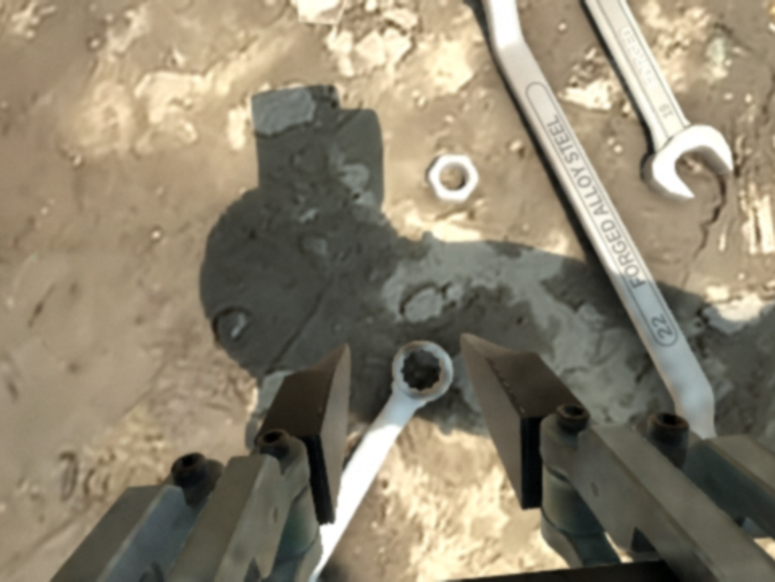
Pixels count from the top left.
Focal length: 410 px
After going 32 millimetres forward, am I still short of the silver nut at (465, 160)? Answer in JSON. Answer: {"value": true}
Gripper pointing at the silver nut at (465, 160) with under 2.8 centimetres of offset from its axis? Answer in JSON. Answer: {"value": false}
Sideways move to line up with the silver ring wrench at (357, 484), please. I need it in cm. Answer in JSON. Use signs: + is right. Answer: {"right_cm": -1.8}
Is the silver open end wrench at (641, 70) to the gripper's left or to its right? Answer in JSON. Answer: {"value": "right"}
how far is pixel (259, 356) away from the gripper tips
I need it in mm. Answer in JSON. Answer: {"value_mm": 90}
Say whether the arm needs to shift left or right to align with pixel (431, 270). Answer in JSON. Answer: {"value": "right"}
